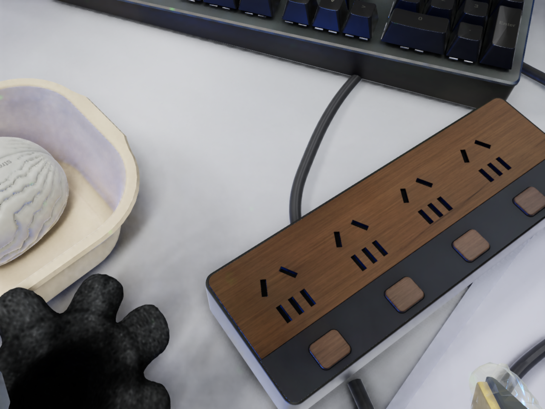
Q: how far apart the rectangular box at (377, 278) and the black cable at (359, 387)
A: about 5.0cm
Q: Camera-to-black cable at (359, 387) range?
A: about 25.1cm
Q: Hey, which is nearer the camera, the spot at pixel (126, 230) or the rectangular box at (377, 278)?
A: the rectangular box at (377, 278)
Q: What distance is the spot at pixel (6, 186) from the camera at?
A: about 25.9cm
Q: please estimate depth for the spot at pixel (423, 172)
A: about 27.8cm
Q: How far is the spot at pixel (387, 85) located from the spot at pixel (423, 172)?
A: about 9.6cm
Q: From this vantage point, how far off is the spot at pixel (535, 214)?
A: about 26.7cm
